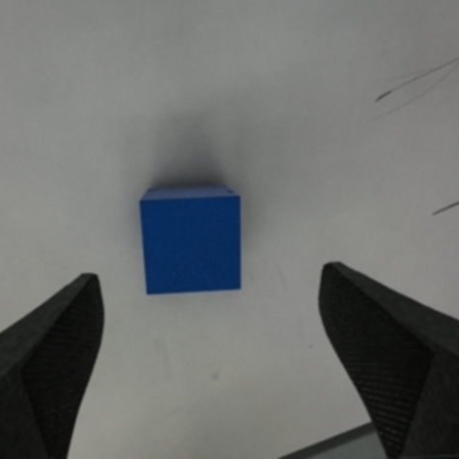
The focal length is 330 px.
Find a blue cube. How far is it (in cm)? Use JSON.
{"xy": [181, 251], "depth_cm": 16.6}
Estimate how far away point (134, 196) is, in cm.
20.8
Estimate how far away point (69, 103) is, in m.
0.19
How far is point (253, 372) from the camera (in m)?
0.24
